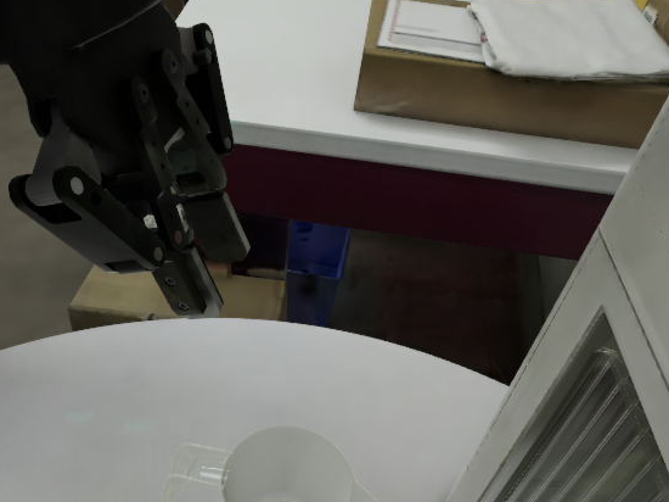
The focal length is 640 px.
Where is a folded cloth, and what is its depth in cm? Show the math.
Pixel: (554, 40)
Opposite edges: (480, 40), (657, 35)
Apparent size = √((657 − 480)² + (40 − 35)²) = 177 px
Actual size ≈ 20.5 cm
Distance from the camera = focal length × actual size / apparent size = 640 × 20.5 / 177 = 74.1 cm
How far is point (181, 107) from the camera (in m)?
0.259
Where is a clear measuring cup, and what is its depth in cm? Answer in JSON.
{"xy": [270, 498], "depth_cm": 46.4}
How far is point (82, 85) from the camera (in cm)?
21.3
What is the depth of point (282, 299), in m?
0.976
